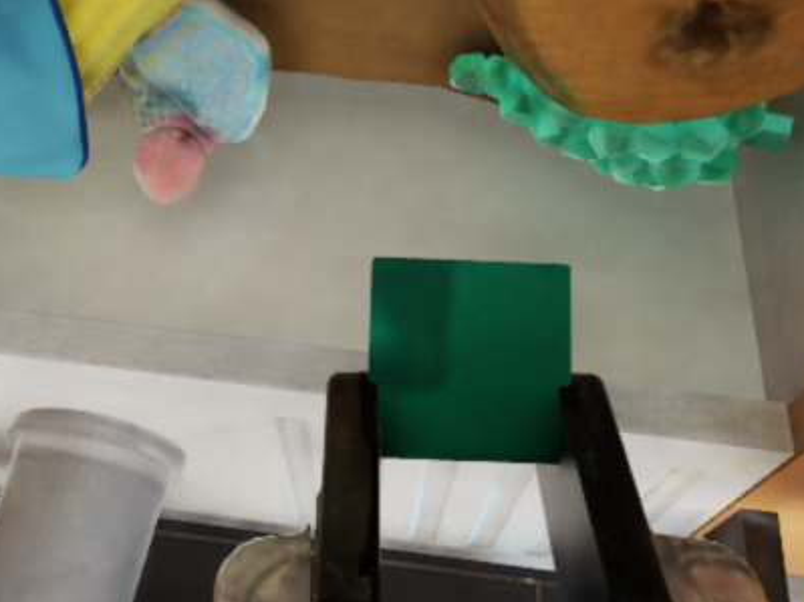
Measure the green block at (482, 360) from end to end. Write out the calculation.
Actual span ≈ 2.9 cm
Opposite edges: (368, 357), (571, 364)
Span in pixels = √((571 − 368)² + (364 − 357)²) = 203 px
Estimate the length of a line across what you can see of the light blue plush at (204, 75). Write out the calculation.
Actual span ≈ 4.1 cm
Opposite edges: (135, 147), (253, 25)
Span in pixels = √((253 − 135)² + (147 − 25)²) = 170 px
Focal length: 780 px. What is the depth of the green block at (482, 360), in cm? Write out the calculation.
Depth = focal length × actual span ÷ span in pixels = 780 × 2.9 ÷ 203 = 11.1 cm
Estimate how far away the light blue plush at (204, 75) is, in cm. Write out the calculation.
Depth = focal length × actual span ÷ span in pixels = 780 × 4.1 ÷ 170 = 18.8 cm
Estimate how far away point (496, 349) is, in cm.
11.2
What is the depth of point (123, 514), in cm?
19.0
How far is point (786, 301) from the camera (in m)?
0.179
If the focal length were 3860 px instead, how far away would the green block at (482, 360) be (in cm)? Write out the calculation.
Depth = focal length × actual span ÷ span in pixels = 3860 × 2.9 ÷ 203 = 55.1 cm
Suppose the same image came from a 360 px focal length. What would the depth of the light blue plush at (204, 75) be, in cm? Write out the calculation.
Depth = focal length × actual span ÷ span in pixels = 360 × 4.1 ÷ 170 = 8.7 cm
